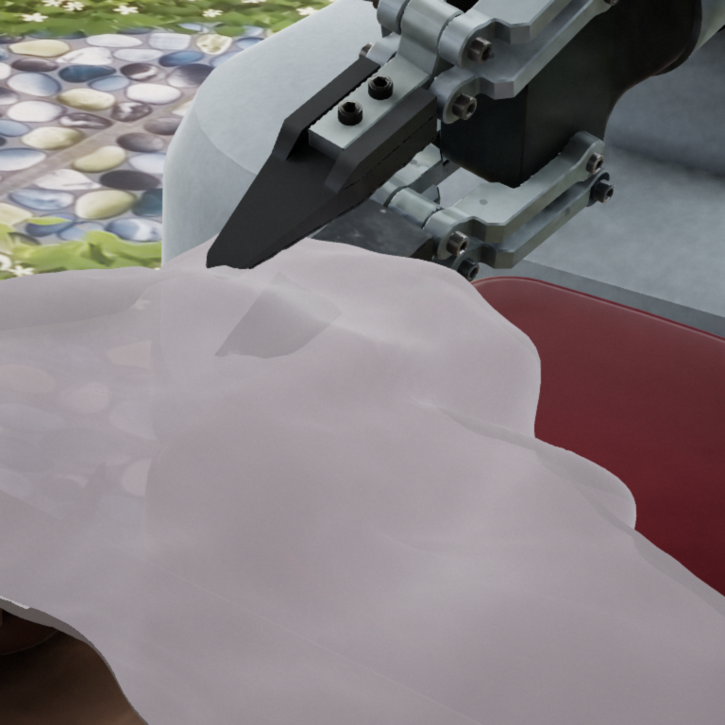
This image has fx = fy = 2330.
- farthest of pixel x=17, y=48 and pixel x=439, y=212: pixel x=17, y=48
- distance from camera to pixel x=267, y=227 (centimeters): 47.3
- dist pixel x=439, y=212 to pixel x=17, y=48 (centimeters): 157.3
